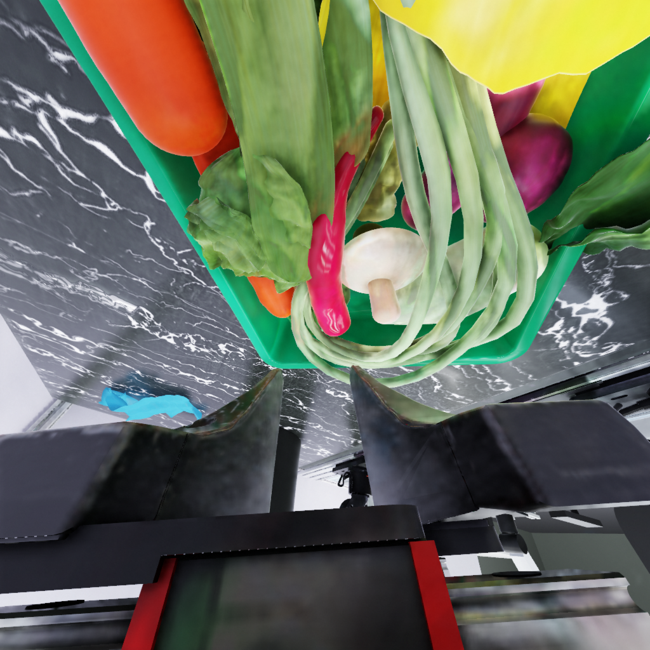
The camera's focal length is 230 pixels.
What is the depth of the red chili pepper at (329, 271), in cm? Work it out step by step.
Physical size ≈ 12.3 cm
Endpoints: (326, 334), (336, 165)
Size in pixels = √((336 − 326)² + (334 − 165)²) = 169 px
Depth = focal length × physical size / size in pixels = 230 × 12.3 / 169 = 16.7 cm
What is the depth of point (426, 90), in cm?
8.2
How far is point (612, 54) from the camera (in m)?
0.06
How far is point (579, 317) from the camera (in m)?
0.24
